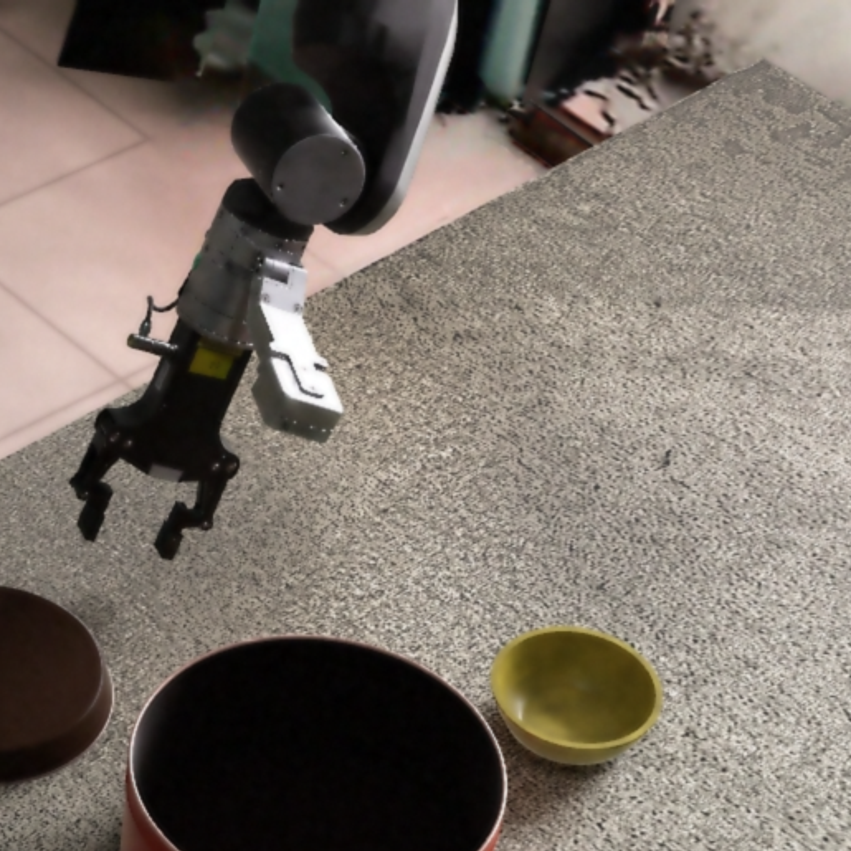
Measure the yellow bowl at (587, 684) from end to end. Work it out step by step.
Physical size ≈ 10.4 cm
Edge pixels: (492, 695), (662, 695)
Size in pixels = 662 − 492 = 170 px
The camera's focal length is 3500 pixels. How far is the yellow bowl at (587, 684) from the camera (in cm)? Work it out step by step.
Distance from the camera = focal length × physical size ÷ size in pixels = 3500 × 10.4 ÷ 170 = 214.1 cm
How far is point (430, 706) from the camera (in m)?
2.012
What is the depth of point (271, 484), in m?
2.248
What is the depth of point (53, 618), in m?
2.097
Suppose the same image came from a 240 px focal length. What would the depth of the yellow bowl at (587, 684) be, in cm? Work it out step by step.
Distance from the camera = focal length × physical size ÷ size in pixels = 240 × 10.4 ÷ 170 = 14.7 cm
